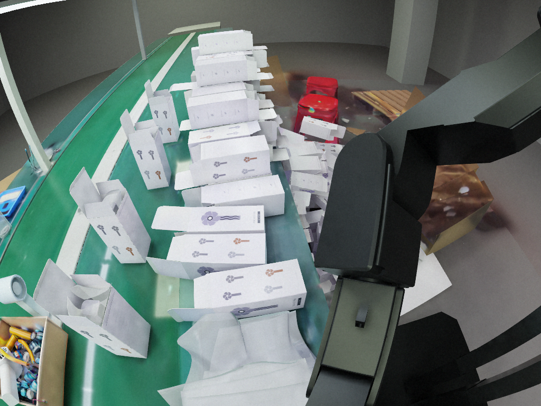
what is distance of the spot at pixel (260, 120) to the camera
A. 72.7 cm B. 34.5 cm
A. 72.7 cm
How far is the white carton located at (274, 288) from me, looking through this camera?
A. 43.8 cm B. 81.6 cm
A. 43.8 cm
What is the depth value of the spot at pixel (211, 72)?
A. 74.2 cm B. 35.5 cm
A. 74.2 cm
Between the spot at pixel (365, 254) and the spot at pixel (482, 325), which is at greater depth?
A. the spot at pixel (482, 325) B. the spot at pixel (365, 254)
A. the spot at pixel (482, 325)
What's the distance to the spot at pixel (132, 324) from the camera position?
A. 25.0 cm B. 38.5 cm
B. 38.5 cm
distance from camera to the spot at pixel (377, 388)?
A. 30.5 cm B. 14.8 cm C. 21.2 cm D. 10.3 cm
C. 21.2 cm
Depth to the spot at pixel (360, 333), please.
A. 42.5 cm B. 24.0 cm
B. 24.0 cm
